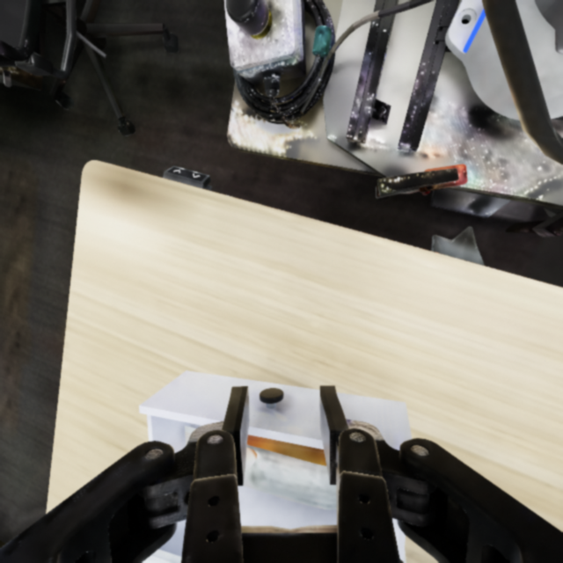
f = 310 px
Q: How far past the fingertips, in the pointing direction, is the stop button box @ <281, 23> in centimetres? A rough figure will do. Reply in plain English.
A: About 22 centimeters, forward only.
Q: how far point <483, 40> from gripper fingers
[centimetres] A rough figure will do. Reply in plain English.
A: Around 36 centimeters, I'd say.
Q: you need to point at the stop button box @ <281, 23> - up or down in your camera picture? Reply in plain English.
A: Shift up.
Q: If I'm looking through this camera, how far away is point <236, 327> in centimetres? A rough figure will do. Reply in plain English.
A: Estimated at 34 centimeters.
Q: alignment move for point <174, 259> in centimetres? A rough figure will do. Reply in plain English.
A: Move 12 centimeters to the left and 6 centimeters up to align with point <174, 259>.
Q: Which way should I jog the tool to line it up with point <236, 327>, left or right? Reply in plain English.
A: Should be left.
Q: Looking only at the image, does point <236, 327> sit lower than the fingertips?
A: No.
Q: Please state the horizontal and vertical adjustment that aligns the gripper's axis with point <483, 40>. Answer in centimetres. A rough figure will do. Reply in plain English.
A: To center point <483, 40> on the tool axis, the gripper moves 18 centimeters to the right and 26 centimeters up.
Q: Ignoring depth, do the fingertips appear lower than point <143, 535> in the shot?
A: No.
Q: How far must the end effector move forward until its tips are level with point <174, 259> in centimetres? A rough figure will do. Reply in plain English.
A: 21 centimeters forward.
